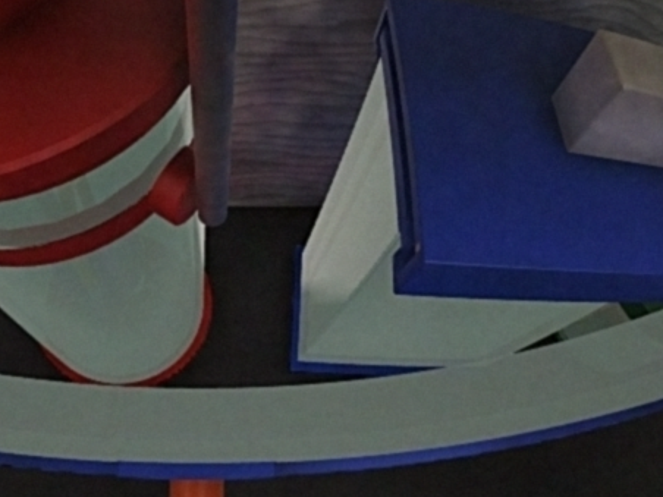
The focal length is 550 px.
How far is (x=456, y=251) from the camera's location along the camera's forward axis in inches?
2.93

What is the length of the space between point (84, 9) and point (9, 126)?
0.052 ft

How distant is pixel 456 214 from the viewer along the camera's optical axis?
77 mm

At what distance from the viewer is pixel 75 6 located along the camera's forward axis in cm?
4.8

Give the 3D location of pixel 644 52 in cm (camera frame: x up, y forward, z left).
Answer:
(2.8, 7.6, -5.2)

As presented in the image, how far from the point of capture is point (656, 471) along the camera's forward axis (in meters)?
0.193

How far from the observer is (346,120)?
151 mm

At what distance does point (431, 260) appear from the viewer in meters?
0.073

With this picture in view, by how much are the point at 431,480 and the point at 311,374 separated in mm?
57

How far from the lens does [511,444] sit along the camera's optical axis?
4.32 inches

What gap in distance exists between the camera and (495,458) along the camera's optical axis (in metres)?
0.183

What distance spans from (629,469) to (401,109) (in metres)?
0.188

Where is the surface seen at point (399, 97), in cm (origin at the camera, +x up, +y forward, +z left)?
(2.4, 8.9, -1.2)

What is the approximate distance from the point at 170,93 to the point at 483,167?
0.164 ft

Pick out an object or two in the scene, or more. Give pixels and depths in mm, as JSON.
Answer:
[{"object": "red lid", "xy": [0, 66], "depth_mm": 43}, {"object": "blue lid", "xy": [500, 140], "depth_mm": 84}]
